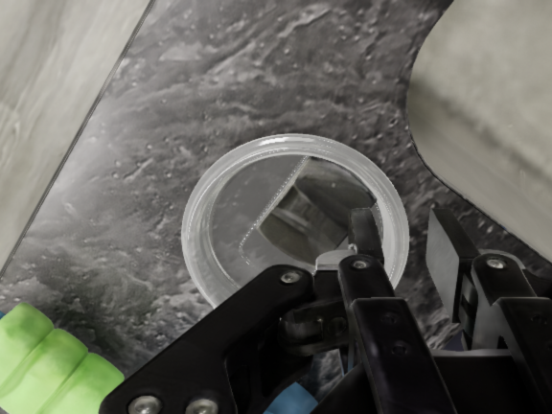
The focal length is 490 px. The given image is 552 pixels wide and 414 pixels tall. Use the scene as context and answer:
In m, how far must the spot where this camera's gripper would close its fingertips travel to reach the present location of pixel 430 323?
0.070

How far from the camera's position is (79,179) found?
203 mm

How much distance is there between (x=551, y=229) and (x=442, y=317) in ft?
0.384

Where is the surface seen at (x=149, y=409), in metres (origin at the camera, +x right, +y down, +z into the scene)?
(-0.021, 0.034, 0.084)

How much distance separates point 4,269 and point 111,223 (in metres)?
0.056

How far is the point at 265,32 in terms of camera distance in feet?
0.576

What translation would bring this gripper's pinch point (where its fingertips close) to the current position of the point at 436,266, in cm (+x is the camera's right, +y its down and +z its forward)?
(1.0, 0.9, -1.3)

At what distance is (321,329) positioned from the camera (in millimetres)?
125

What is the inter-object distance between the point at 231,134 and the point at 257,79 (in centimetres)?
2.4

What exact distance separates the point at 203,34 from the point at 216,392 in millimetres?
132

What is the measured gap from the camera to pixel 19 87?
3.560 ft

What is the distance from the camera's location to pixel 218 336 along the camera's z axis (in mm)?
101

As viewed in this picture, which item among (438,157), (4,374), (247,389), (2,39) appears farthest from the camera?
(2,39)

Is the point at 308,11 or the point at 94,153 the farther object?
the point at 94,153

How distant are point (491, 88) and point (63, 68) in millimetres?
975

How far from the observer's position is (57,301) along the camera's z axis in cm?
22.7

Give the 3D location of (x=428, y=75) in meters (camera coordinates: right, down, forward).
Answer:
(0.100, -0.086, 0.314)

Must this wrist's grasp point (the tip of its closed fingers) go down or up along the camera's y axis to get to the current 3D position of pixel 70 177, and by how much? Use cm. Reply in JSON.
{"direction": "up", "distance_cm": 2.2}

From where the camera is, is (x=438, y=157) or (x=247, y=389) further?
(x=438, y=157)

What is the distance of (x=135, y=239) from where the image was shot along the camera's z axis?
212mm

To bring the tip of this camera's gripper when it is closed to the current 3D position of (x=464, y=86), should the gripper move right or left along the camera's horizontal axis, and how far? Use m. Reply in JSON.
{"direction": "right", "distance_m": 0.082}

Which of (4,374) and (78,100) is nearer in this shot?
(4,374)

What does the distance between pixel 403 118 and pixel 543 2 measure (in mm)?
186

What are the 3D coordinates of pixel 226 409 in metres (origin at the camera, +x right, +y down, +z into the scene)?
(-0.008, 0.034, 0.083)

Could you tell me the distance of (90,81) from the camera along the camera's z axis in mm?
1068

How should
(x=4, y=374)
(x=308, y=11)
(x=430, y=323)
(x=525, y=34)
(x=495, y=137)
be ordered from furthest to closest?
1. (x=495, y=137)
2. (x=525, y=34)
3. (x=430, y=323)
4. (x=4, y=374)
5. (x=308, y=11)

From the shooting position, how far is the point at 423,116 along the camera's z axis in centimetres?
29.7
